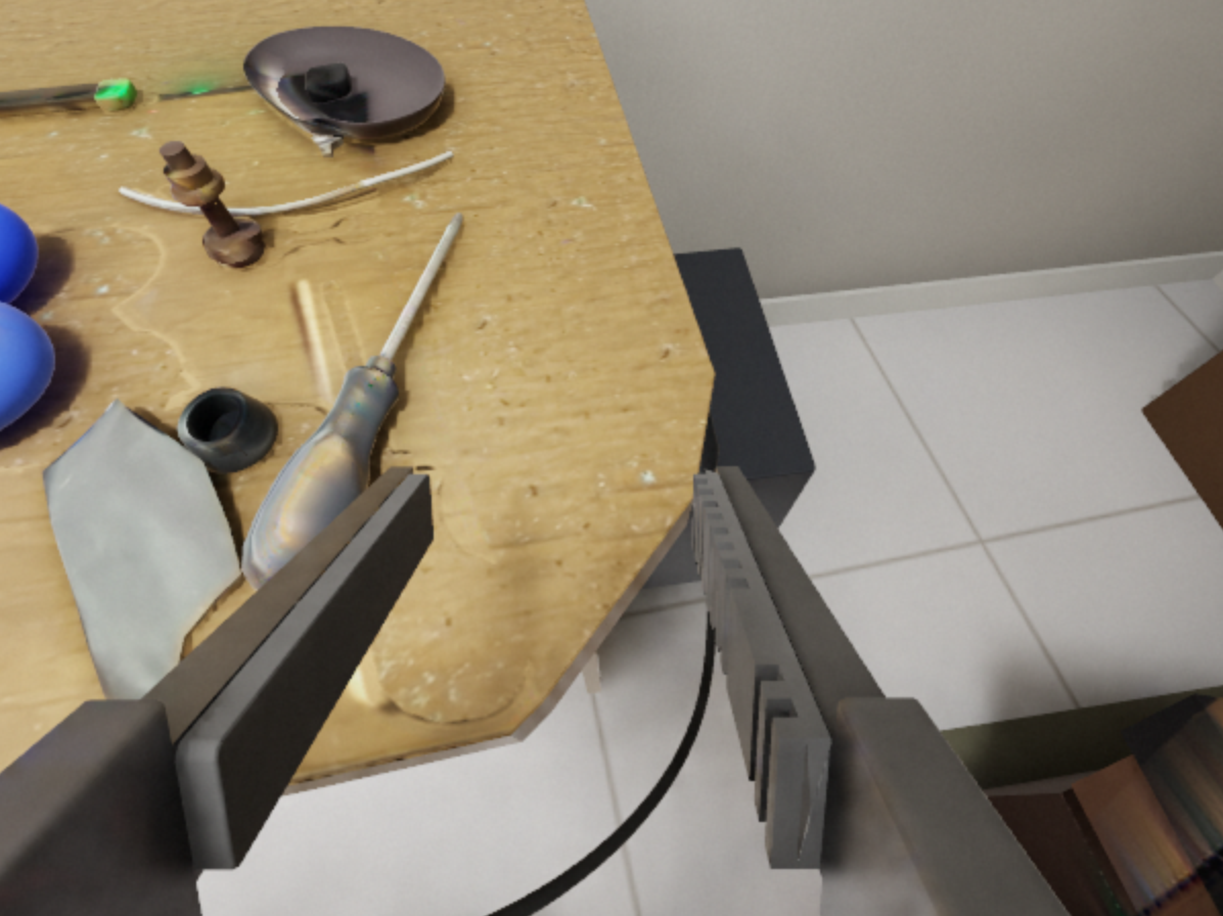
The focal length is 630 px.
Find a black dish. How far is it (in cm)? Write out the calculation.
Pixel: (387, 62)
Opposite edges: (250, 82), (445, 82)
Span in the image = 445 − 250 = 195 px
Real span ≈ 8.6 cm
Depth = focal length × real span ÷ span in the image = 630 × 8.6 ÷ 195 = 27.8 cm
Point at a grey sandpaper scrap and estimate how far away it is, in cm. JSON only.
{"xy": [158, 557], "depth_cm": 16.2}
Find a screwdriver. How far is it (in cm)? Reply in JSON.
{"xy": [285, 532], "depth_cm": 14.8}
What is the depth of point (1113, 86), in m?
0.815
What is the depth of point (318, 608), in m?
0.063
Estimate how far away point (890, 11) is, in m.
0.691
